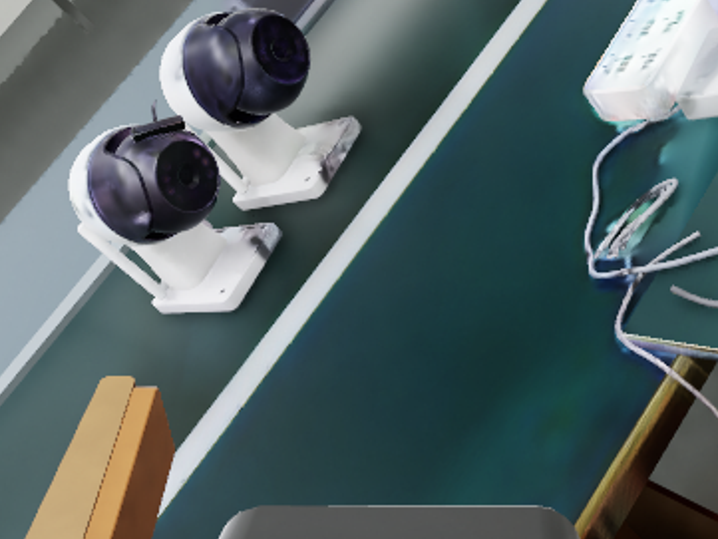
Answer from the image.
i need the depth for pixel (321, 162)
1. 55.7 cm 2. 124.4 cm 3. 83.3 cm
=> 2. 124.4 cm
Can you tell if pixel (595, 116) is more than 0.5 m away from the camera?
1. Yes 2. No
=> 1. Yes
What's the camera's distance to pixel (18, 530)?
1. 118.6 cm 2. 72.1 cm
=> 1. 118.6 cm
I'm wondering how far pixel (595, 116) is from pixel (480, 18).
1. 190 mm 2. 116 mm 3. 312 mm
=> 3. 312 mm
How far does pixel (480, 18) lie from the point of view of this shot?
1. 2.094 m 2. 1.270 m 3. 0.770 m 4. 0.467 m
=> 2. 1.270 m
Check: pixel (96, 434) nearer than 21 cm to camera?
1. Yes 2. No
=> 1. Yes
